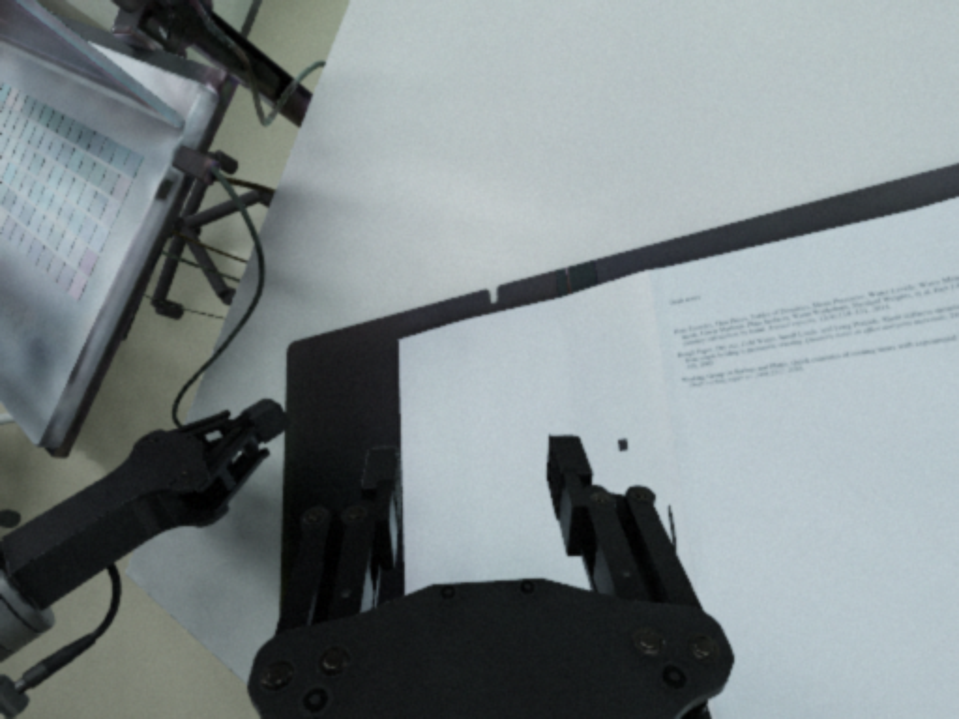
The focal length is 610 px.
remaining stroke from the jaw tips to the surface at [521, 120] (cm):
31.7
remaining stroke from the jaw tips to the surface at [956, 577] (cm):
2.0
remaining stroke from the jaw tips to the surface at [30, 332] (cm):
26.6
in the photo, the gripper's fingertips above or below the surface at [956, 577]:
above
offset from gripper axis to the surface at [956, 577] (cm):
20.6 to the right, 9.4 down
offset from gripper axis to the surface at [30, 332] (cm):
30.5 to the left, 9.1 down
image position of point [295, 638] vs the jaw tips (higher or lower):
lower
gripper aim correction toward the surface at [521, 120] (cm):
5.3 to the right, 4.1 up
